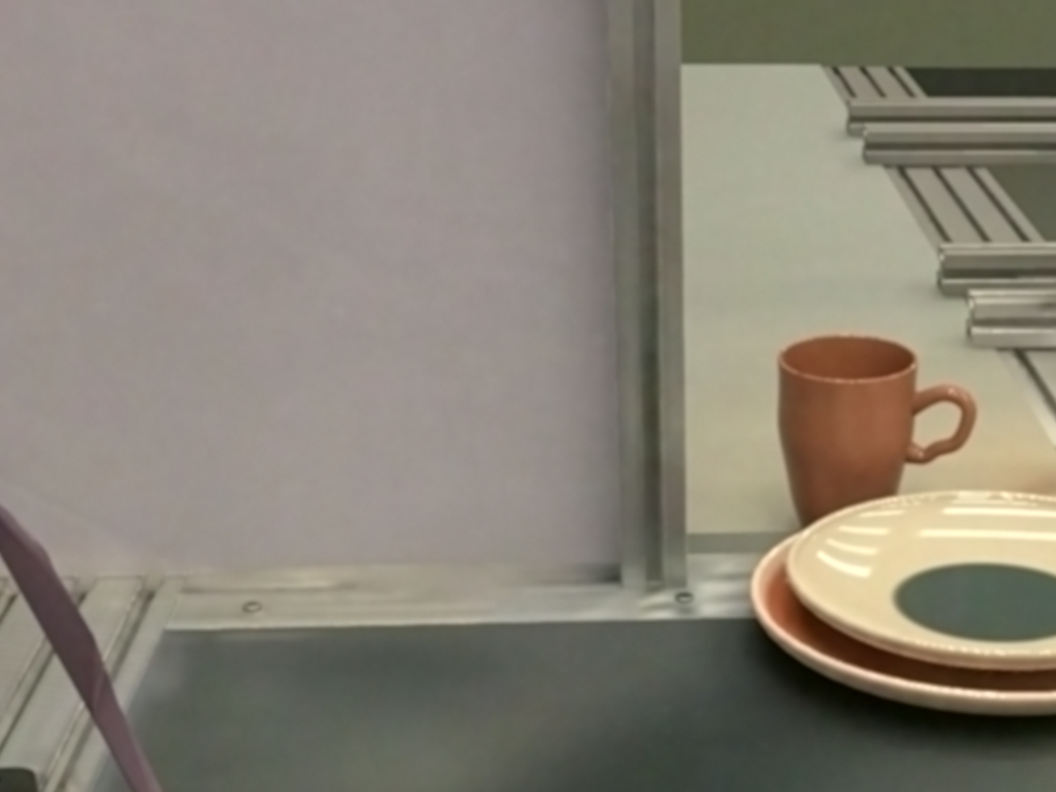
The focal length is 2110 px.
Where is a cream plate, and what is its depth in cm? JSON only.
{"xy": [1029, 609], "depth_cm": 90.0}
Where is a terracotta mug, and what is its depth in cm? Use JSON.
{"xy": [859, 442], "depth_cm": 97.8}
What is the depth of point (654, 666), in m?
0.885
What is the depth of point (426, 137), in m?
0.897
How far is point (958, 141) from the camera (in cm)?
180.0
